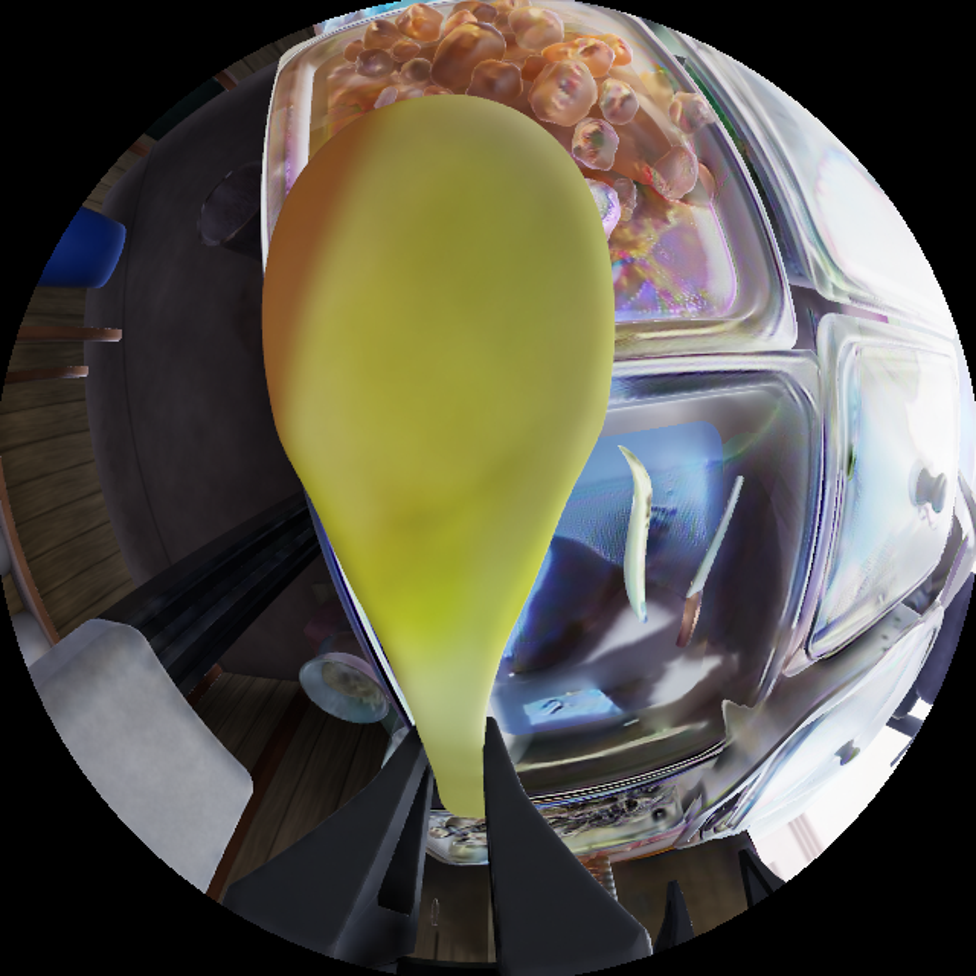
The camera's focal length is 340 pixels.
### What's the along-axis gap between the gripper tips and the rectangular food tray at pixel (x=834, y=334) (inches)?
2.4 inches.

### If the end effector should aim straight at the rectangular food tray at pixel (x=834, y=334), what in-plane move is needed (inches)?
Right: 8.0 inches, then up: 5.8 inches.

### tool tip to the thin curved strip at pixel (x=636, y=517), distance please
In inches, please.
6.0 inches.

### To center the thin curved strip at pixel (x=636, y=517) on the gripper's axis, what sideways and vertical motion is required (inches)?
Right: 3.8 inches, then up: 0.9 inches.

